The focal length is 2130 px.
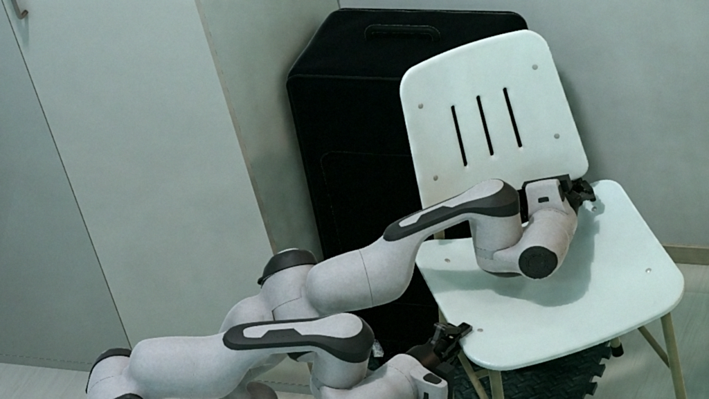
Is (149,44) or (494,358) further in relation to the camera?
(149,44)

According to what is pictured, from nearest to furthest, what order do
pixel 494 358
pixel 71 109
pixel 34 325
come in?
pixel 494 358 → pixel 71 109 → pixel 34 325

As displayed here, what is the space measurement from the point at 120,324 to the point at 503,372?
0.875m

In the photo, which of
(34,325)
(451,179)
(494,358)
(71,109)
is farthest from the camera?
(34,325)

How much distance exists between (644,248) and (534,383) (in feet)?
2.139

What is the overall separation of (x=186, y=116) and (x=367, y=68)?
381mm

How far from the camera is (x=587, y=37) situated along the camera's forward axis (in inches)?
177.13

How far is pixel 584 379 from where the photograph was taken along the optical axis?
4.525 metres

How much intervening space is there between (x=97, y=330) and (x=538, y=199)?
1.288m

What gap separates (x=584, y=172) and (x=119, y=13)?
0.966 m

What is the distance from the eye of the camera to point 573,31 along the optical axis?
450.4 cm

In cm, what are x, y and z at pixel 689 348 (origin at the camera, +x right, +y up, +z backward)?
(71.6, -31.9, -454.7)

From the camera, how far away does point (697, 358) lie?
451.6 cm

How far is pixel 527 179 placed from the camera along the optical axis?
4.150 metres

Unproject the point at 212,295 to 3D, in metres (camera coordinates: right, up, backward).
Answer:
(-0.308, -0.208, -4.616)

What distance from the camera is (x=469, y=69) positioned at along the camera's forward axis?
4045 mm

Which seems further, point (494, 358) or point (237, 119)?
point (237, 119)

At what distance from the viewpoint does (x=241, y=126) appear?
430.8 cm

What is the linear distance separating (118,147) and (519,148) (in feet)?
2.858

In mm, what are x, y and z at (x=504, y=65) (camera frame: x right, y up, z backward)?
(286, 256, -4054)

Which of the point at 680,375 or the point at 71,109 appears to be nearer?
the point at 680,375

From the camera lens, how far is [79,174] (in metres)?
4.536

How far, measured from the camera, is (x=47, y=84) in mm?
4400
